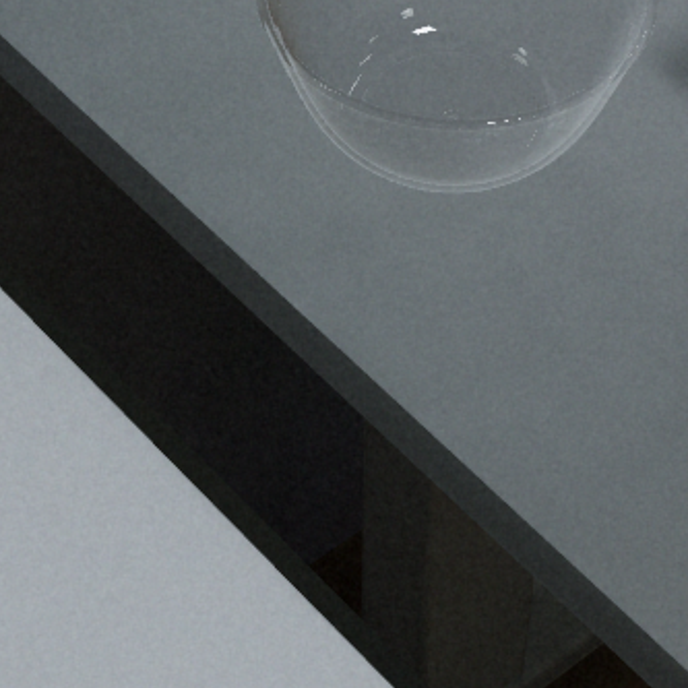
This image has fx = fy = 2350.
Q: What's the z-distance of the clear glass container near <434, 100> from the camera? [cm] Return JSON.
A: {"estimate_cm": 55}
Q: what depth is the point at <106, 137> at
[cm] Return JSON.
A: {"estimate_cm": 55}
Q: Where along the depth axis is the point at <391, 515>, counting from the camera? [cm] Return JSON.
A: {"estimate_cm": 113}
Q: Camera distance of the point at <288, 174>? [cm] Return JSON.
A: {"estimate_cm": 54}
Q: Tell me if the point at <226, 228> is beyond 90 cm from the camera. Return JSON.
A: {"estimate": false}
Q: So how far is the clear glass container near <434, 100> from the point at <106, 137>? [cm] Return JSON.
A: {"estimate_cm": 8}
